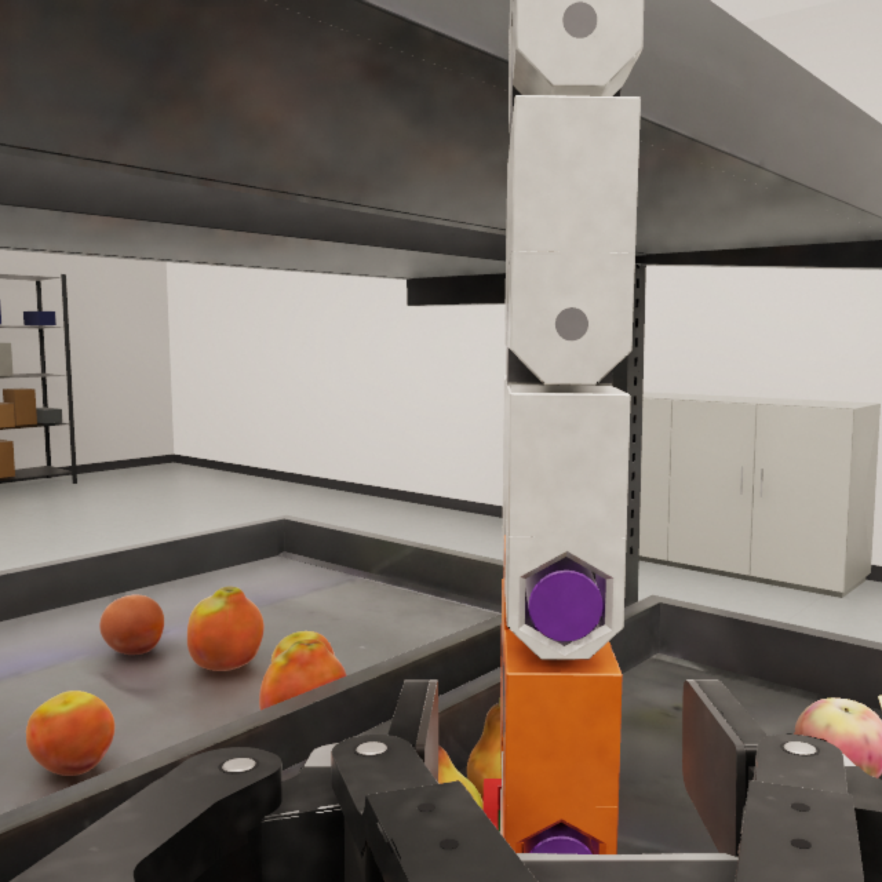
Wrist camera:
Per the wrist feed, pointing the jaws at the surface at 409,19 needs a move up.
For the jaws to reach the surface at 112,69, they need to travel 16.7 centimetres to the left, 20.3 centimetres up and 18.0 centimetres forward.
With respect to the gripper tips, the lateral displacement of the surface at 409,19 is 4.1 centimetres to the left.
I need to move sideways to line up with the surface at 174,39, and the move is 12.9 centimetres to the left.
